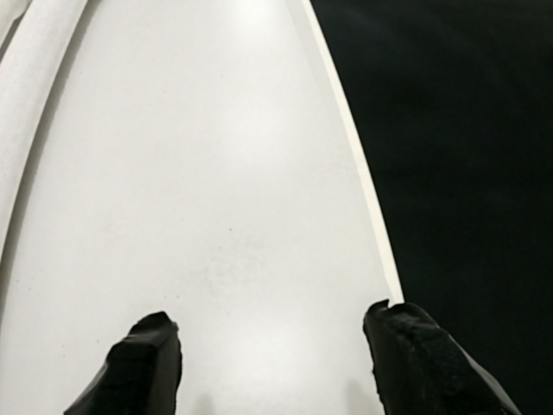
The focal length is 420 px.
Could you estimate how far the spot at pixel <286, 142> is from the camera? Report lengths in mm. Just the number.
209
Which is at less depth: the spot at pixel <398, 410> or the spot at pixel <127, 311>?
spot at pixel <398, 410>
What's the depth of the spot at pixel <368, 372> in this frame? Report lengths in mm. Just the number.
148
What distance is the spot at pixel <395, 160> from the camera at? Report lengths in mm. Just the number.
253
